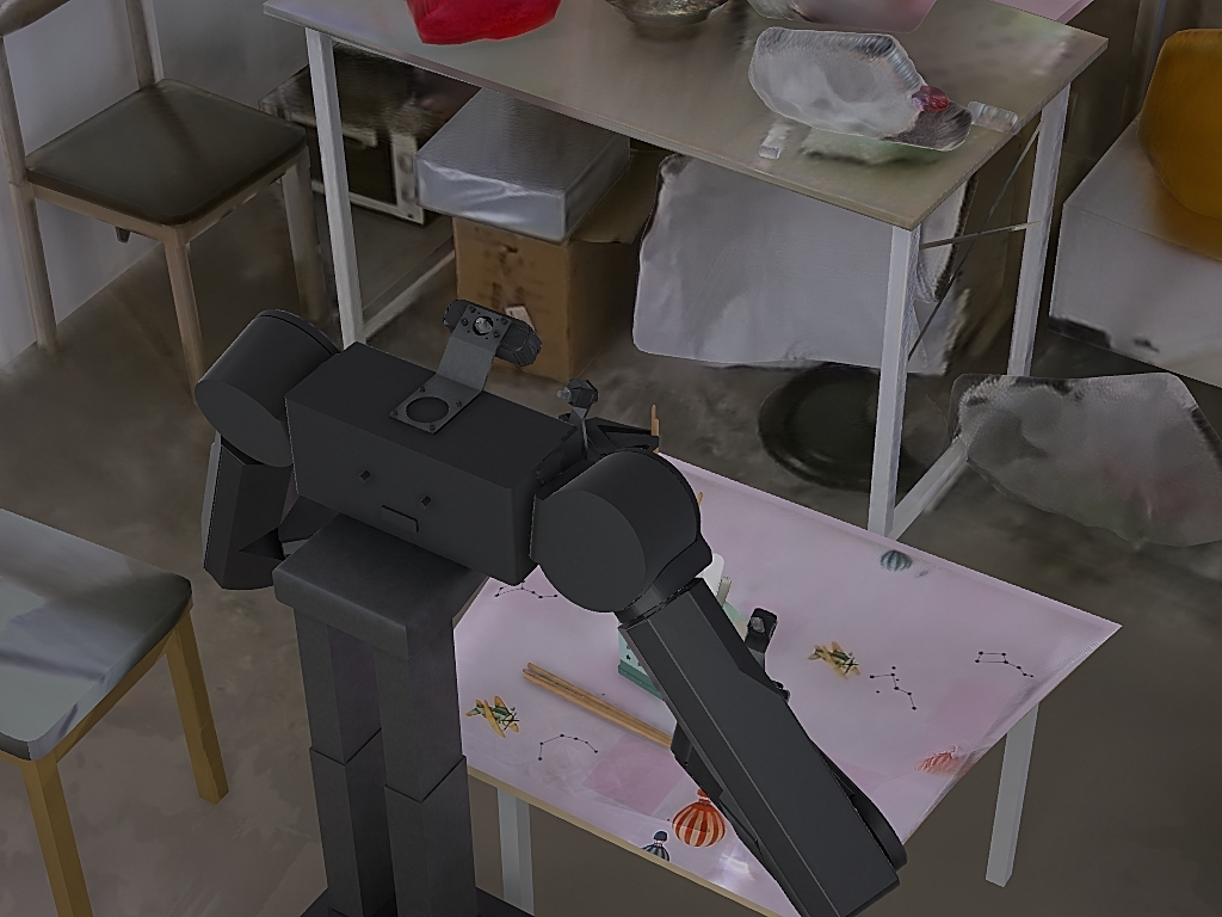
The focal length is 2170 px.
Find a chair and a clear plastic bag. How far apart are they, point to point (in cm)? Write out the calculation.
Chair: pixel (140, 157), depth ≈ 387.9 cm
Clear plastic bag: pixel (1026, 447), depth ≈ 369.2 cm
Offset in the image plane ≈ 163.2 cm
Depth offset = 387.9 − 369.2 = 18.7 cm
Total distance = √(offset in the image plane² + depth offset²) = √(163.2² + 18.7²) = 164.3 cm
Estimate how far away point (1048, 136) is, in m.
3.616
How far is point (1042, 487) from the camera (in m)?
3.715
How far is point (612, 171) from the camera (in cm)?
396.3
